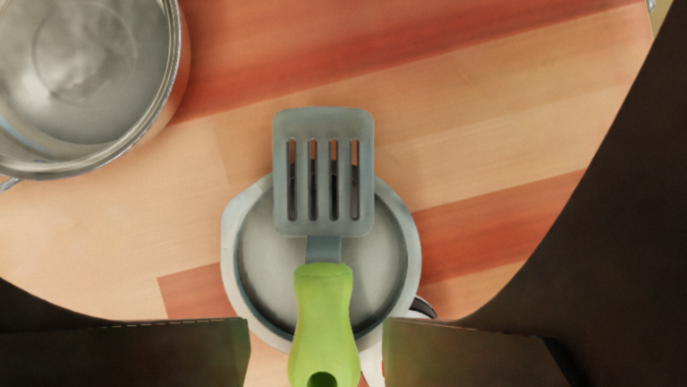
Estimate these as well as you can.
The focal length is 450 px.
| the spot at (x=369, y=270) side relative to gripper (left/right) | right |
| the spot at (x=209, y=10) from fingertips, gripper axes | left 4.6 cm; up 6.8 cm; forward 10.5 cm |
| in-plane offset from the tool axis to the spot at (x=80, y=118) | left 9.8 cm; up 2.9 cm |
| forward gap from the fingertips along the approach axis to the spot at (x=80, y=118) | 8.7 cm |
| the spot at (x=369, y=270) z-depth | 15.9 cm |
